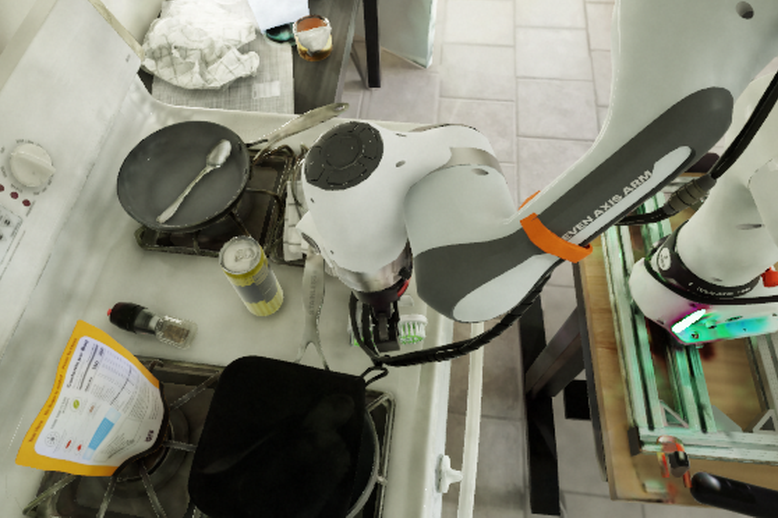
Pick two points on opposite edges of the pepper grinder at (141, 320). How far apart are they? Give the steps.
Actual size: about 12.7 cm
Endpoints: (109, 310), (195, 337)
Size in pixels = sqrt((195 - 109)^2 + (337 - 310)^2) = 90 px
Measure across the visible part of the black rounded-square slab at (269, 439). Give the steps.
Actual size: about 17.6 cm
Endpoints: (200, 433), (360, 447)
Size in pixels = sqrt((360 - 200)^2 + (447 - 433)^2) = 161 px
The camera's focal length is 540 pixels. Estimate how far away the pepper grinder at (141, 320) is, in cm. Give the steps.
Distance from the camera = focal length * actual size / size in pixels = 540 * 12.7 / 90 = 76.2 cm
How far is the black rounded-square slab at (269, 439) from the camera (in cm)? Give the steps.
Distance from the camera = focal length * actual size / size in pixels = 540 * 17.6 / 161 = 59.0 cm
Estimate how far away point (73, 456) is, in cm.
56.6
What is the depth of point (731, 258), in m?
0.694
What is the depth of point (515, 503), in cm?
146.2
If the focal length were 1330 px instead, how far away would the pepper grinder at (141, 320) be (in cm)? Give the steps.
Distance from the camera = focal length * actual size / size in pixels = 1330 * 12.7 / 90 = 187.7 cm
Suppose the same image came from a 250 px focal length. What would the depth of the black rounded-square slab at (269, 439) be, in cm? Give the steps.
Distance from the camera = focal length * actual size / size in pixels = 250 * 17.6 / 161 = 27.3 cm
